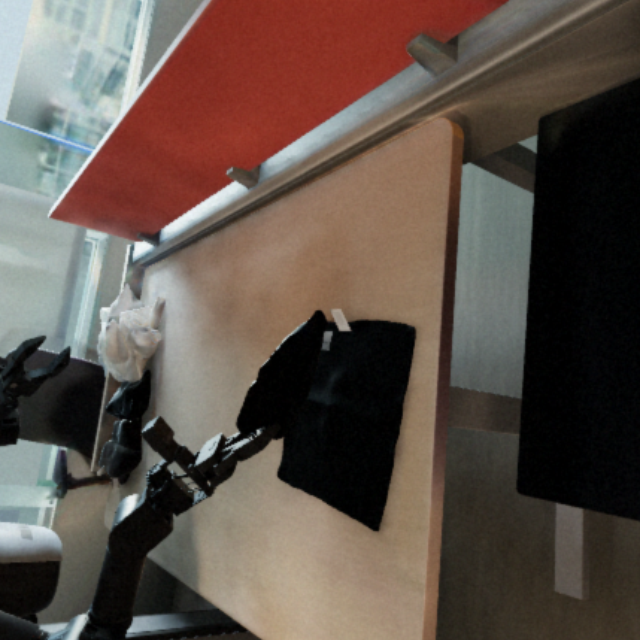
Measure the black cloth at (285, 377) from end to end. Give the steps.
True span: about 23.4 cm
Edges: (260, 427), (319, 310)
Apparent span = sqrt((319 - 260)^2 + (427 - 310)^2) = 131 px
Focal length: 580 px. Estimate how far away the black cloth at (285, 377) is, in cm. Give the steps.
Distance = focal length * true span / apparent span = 580 * 23.4 / 131 = 103.6 cm
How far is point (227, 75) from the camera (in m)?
0.989
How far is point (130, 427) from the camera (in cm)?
182.9
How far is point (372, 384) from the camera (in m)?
0.948
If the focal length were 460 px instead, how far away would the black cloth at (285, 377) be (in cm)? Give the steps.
Distance = focal length * true span / apparent span = 460 * 23.4 / 131 = 82.2 cm
